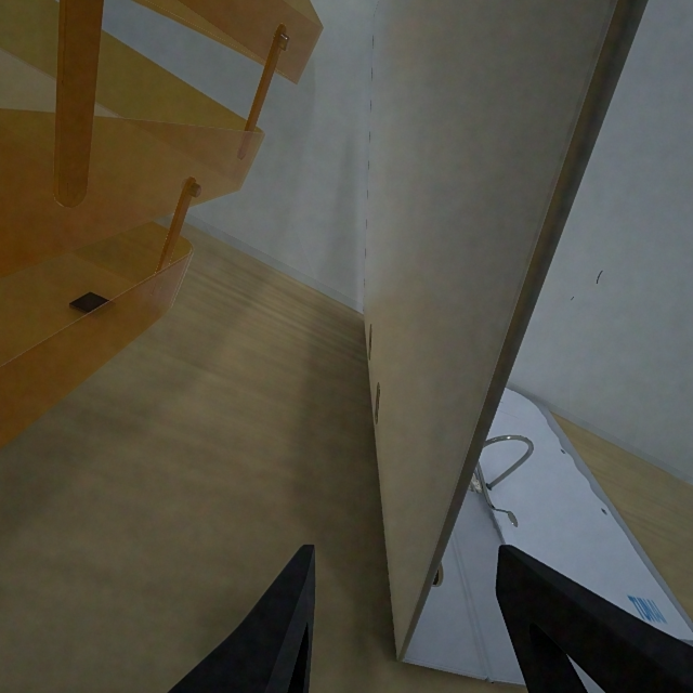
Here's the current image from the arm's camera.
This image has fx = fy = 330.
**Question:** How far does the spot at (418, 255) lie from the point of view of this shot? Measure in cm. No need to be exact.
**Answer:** 11

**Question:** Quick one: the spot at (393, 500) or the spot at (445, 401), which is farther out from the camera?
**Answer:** spot at (393, 500)

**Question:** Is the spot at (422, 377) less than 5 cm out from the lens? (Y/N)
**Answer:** N

